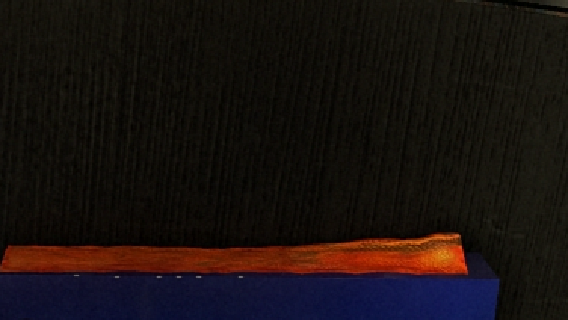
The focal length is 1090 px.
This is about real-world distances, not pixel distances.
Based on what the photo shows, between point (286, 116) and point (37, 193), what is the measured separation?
0.330 ft

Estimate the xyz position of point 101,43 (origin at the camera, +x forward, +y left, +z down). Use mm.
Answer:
(414, 68, -44)

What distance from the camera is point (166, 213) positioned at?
43.5cm

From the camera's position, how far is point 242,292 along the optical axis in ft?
1.367

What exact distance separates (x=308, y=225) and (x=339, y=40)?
77mm

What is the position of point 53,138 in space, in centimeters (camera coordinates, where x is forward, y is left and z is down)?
(42.2, 8.8, -0.8)

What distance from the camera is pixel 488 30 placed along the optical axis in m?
0.427

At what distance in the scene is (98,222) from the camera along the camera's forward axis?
17.07 inches

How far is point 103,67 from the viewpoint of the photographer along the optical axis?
16.39 inches

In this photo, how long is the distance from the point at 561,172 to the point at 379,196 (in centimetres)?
7.7

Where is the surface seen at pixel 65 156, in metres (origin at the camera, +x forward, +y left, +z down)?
(0.425, 0.084, -0.002)

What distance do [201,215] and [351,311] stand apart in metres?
0.071

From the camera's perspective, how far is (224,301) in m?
0.417

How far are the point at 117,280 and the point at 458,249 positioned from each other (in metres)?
0.135

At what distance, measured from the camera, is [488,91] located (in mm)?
434

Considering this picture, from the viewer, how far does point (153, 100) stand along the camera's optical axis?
0.422 m

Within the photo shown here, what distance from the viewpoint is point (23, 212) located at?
429 mm
